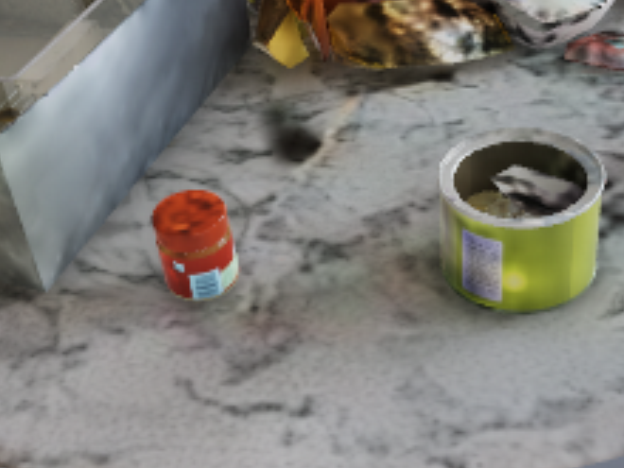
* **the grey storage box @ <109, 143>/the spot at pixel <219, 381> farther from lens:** the grey storage box @ <109, 143>
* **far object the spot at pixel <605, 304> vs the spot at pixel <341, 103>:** the spot at pixel <341, 103>
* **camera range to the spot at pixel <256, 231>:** 0.679 m
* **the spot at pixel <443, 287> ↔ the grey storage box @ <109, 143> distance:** 0.231 m
